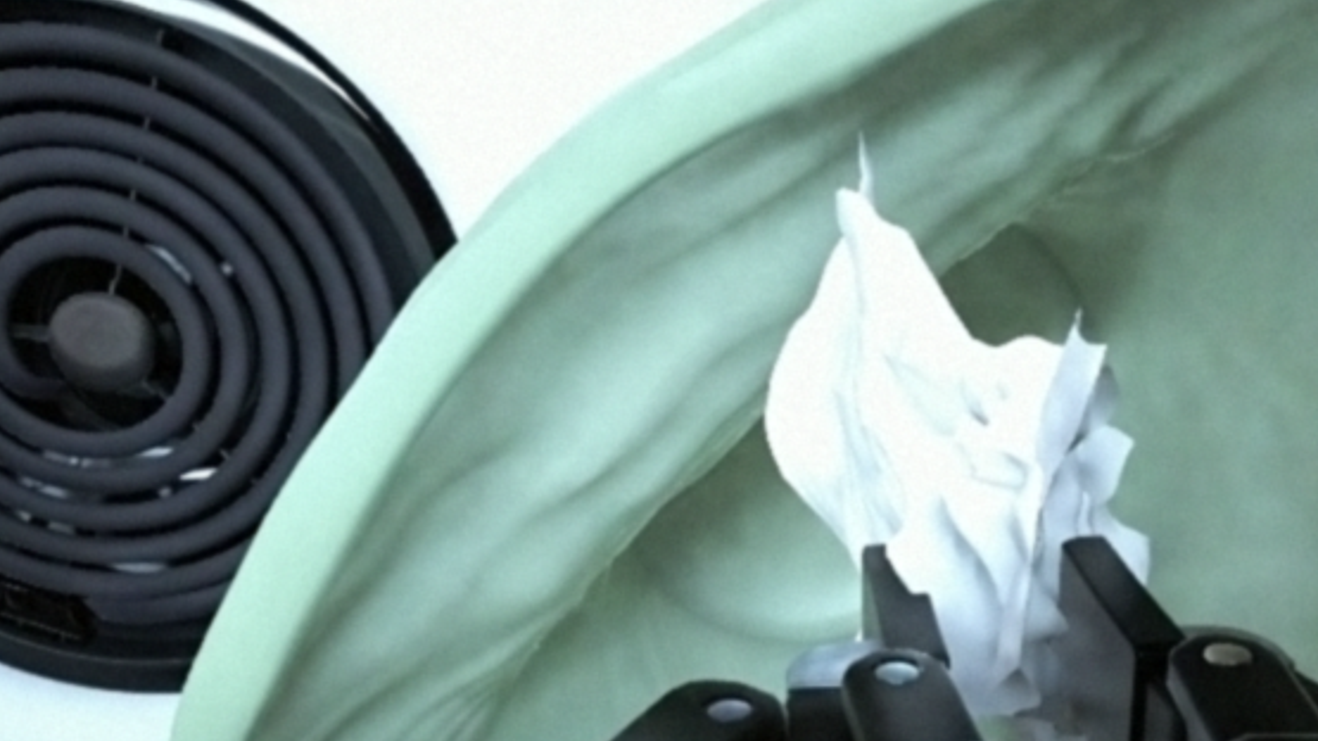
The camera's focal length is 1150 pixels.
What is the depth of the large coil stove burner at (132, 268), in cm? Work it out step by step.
Real span ≈ 19.0 cm
Endpoints: (132, 38), (132, 621)
Span in pixels = 621 − 38 = 583 px
Distance = focal length × real span ÷ span in pixels = 1150 × 19.0 ÷ 583 = 37.5 cm
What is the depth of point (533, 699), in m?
0.30
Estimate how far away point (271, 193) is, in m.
0.35
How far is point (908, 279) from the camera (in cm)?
15.4
